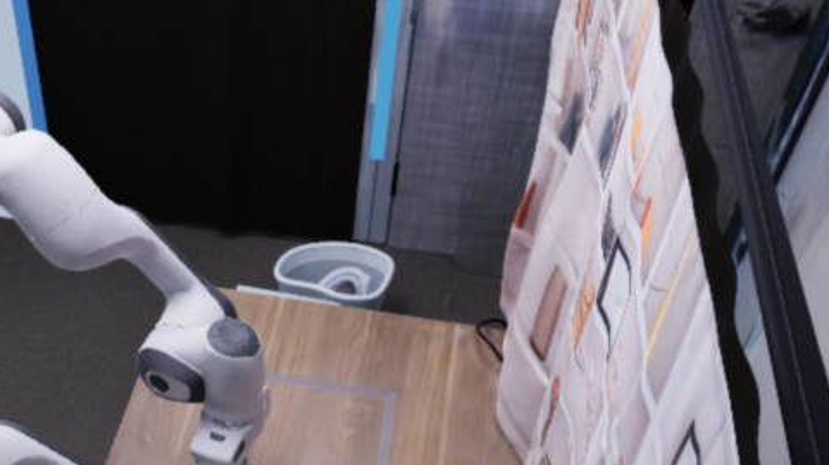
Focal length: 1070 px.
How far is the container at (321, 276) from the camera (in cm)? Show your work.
Actual size ≈ 31.9 cm
Edge pixels: (279, 259), (389, 283)
Size in the image = √((389 - 279)² + (283 - 259)²) = 113 px
Depth = focal length × actual size / size in the image = 1070 × 31.9 / 113 = 302.1 cm
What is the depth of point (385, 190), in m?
3.41
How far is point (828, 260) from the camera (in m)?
2.64
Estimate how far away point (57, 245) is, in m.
1.35
